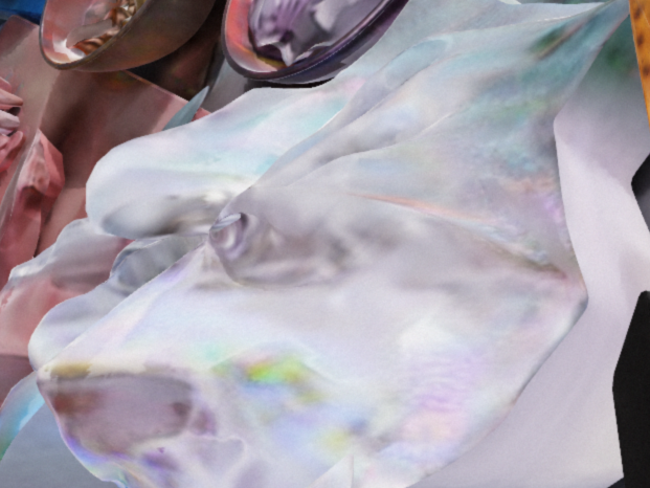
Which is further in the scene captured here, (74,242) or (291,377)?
(74,242)

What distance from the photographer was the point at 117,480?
0.373 m

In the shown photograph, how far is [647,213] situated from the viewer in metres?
0.389

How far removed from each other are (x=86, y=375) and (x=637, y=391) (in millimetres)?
277

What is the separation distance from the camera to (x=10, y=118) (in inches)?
30.72

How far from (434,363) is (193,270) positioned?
0.101 metres

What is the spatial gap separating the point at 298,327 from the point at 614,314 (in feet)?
0.357

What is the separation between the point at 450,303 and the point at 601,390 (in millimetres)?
65

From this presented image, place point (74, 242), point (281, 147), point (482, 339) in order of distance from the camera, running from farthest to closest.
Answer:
point (74, 242), point (281, 147), point (482, 339)

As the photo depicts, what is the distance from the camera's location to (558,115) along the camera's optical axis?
1.209 ft

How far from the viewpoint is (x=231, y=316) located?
0.342 m

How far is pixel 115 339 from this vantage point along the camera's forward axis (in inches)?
13.54

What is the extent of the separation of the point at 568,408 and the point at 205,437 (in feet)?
0.417

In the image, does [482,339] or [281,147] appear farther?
[281,147]

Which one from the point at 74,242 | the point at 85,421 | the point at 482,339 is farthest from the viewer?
the point at 74,242

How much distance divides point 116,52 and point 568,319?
16.59 inches

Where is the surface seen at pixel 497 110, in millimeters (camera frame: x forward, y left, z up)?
(364, -65, 50)

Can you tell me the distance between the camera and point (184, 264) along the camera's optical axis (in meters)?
0.361

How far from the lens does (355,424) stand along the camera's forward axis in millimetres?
305

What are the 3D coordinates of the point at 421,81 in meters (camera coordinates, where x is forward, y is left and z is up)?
(0.372, -0.037, 0.063)

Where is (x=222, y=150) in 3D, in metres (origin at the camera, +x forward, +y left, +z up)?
(0.405, 0.043, 0.039)

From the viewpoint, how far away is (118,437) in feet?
1.129
